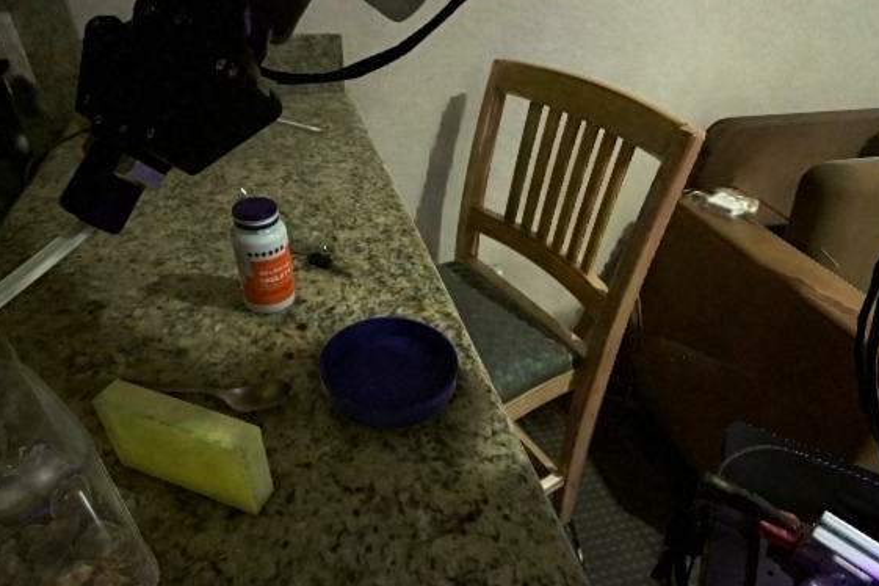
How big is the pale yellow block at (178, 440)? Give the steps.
Real size ≈ 12.4 cm
Edges: (95, 410), (270, 475)
Size in pixels = sqrt((270 - 95)^2 + (475 - 410)^2) = 187 px
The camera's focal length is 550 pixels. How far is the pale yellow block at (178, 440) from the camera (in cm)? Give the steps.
Depth = focal length * real size / size in pixels = 550 * 12.4 / 187 = 36.5 cm
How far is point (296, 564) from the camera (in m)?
0.345
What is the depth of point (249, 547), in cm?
35.3
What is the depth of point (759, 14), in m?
1.254
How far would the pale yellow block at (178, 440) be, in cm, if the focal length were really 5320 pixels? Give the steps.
Depth = focal length * real size / size in pixels = 5320 * 12.4 / 187 = 352.8 cm
